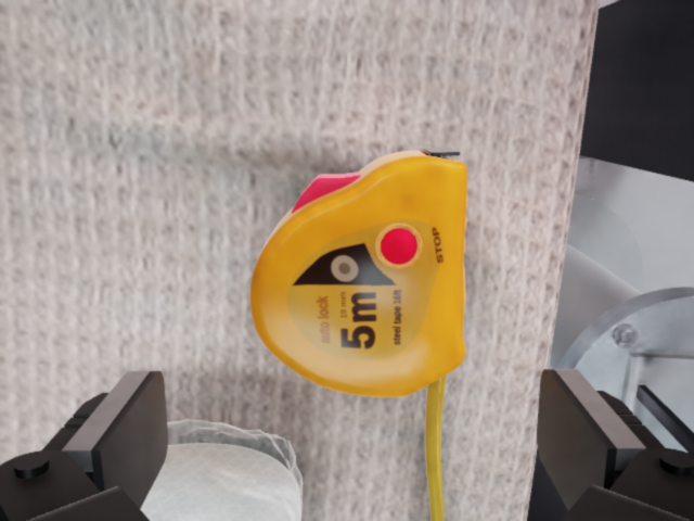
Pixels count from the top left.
**Compute the displacement from the fingertips to the yellow tape measure at pixel 371,265 in the end-effector frame. Give it in centimetres. Leave out the unit. Use signs: + is right and up and forward.**
[0.6, 2.2, 4.2]

**The surface at 651,136: offset from the fingertips, in the hand frame, in centimetres? Leave out the unit. Positive means right and up and forward.**
[22.5, 4.5, 34.5]

**can u tell if the surface at 393,297 is left or right of gripper**
right

**In the left-right direction, how far is the surface at 662,131 from the fingers, in centimetres? Leave out the unit. Use signs: + is right.**
22.5

**From the camera, how far is the surface at 393,297, in centimetres? Leave out the unit.**
19.0

**tcp to the surface at 662,131 along the approach axis, how far
Give it in centimetres. Leave out the unit.**
33.0

